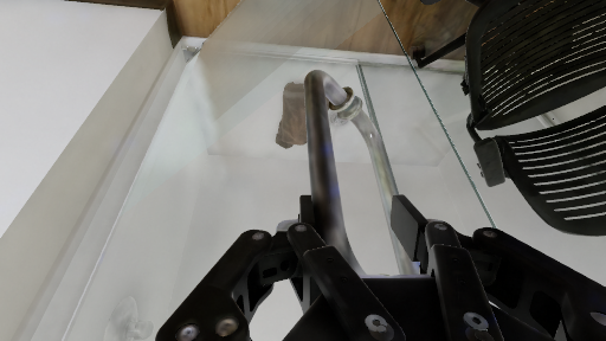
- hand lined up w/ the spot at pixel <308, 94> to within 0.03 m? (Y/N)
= N
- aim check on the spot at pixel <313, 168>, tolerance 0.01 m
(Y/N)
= N
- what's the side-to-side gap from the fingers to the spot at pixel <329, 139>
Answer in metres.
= left: 0.009
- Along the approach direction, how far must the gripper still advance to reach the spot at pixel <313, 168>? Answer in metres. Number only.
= 0.016
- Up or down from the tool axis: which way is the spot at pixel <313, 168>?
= up
